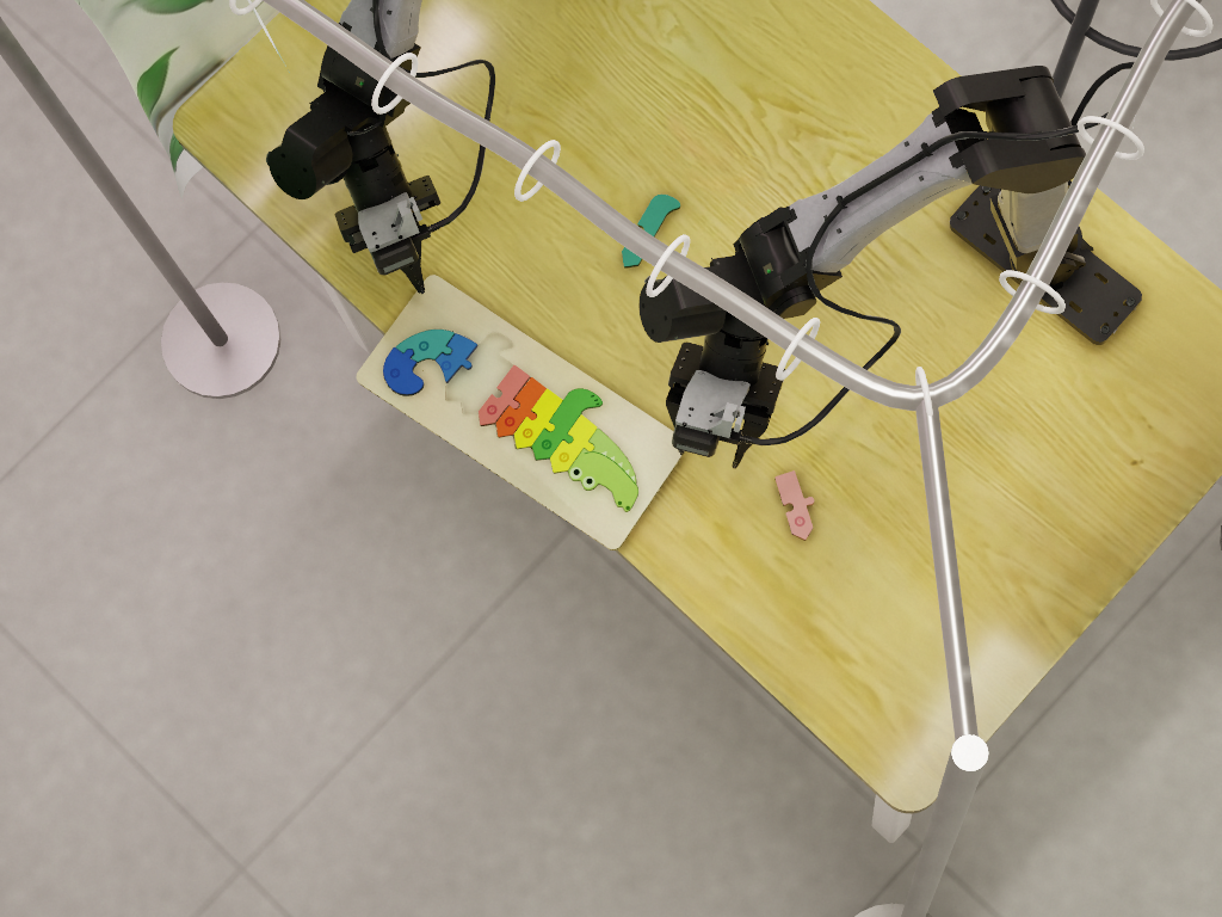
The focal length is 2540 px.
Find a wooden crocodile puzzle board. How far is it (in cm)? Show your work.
Pixel: (504, 352)
Edges: (391, 325), (653, 498)
Apparent size = sqrt((653 - 391)^2 + (498 - 325)^2) = 314 px
True size ≈ 32.5 cm
Distance from the camera = focal length * true size / apparent size = 2540 * 32.5 / 314 = 262.9 cm
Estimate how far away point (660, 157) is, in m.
2.617
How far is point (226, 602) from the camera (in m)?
3.293
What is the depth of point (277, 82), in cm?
267.5
